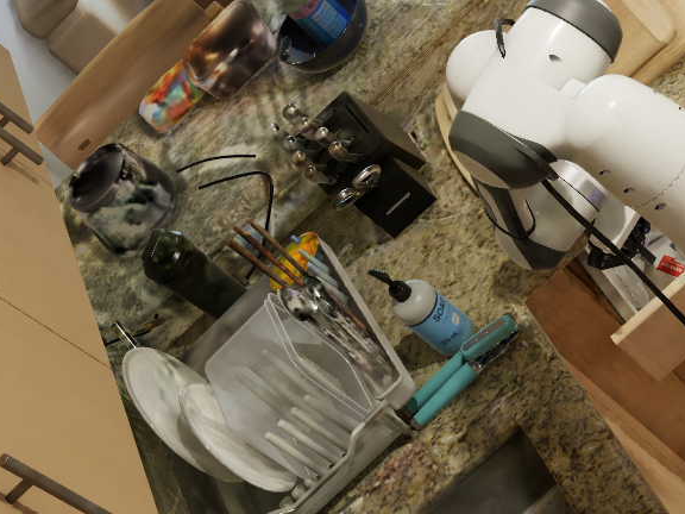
<question>Tell me how far into the scene the spot at pixel [82, 254] sits, measured from the camera. A rough figure will do.</question>
<answer>10 ft.</answer>
<question>I'm trying to tell which is farther from the camera, the blue soap bottle at pixel [440, 318] or the wall cupboard door at pixel [22, 255].</question>
<answer>The blue soap bottle.</answer>
<question>So which is further, the teal can opener at pixel [495, 332] or the spot at pixel [239, 290]?</question>
<answer>The spot at pixel [239, 290].</answer>
